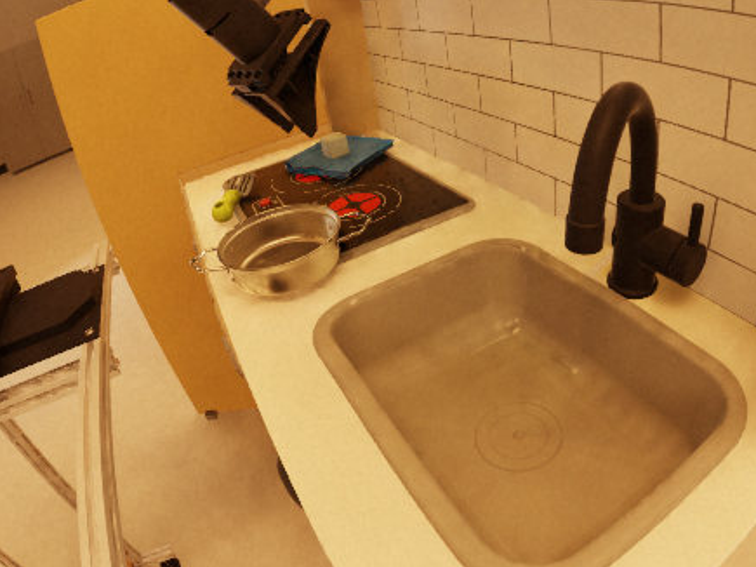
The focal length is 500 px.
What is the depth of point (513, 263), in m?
0.384
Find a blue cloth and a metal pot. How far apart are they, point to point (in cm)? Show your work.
Blue cloth: pixel (378, 146), depth ≈ 59.1 cm
Metal pot: pixel (285, 256), depth ≈ 40.9 cm
Gap in the image plane ≈ 13.8 cm
Depth gap = 59.1 - 40.9 = 18.2 cm
Distance = sqrt(gap in the image plane^2 + depth gap^2) = sqrt(13.8^2 + 18.2^2) = 22.8 cm
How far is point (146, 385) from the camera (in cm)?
125.2
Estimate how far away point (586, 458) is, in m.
0.282
